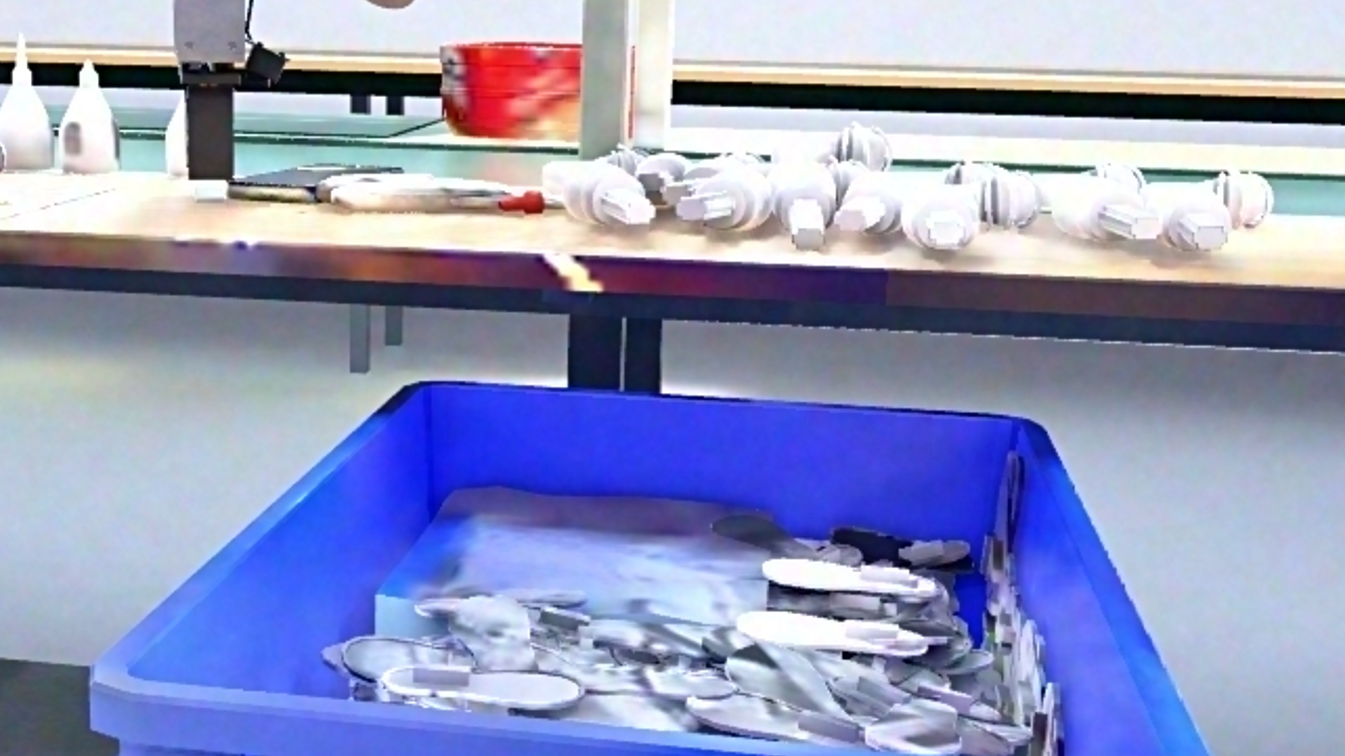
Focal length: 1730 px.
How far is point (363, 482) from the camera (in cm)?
94.9
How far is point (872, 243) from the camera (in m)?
1.046
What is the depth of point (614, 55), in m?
1.245
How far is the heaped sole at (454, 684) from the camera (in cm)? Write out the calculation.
Real span ≈ 9.1 cm
Endpoints: (381, 679), (584, 693)
Span in pixels = √((584 - 381)² + (693 - 679)²) = 203 px
Distance = focal length · real span / span in pixels = 1730 · 9.1 / 203 = 77.6 cm
